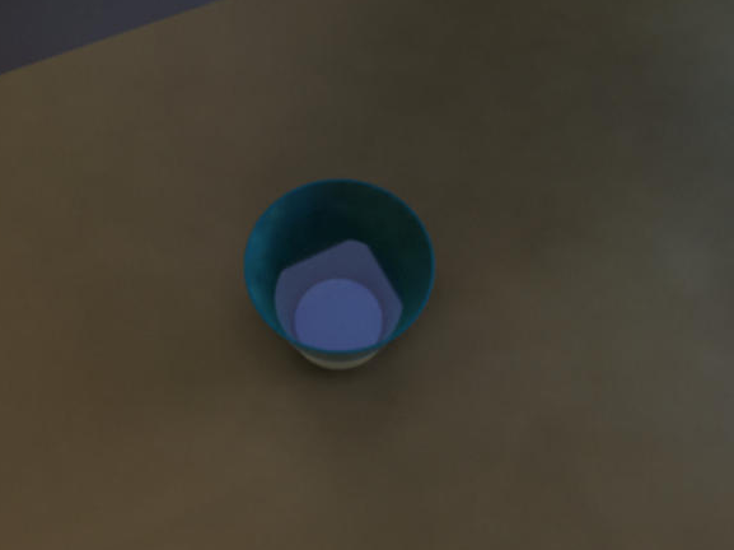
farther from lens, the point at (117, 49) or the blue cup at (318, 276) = point at (117, 49)
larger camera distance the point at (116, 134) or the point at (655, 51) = point at (655, 51)
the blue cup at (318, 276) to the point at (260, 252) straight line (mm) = 39
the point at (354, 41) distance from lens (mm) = 346
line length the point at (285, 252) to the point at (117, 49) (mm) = 240
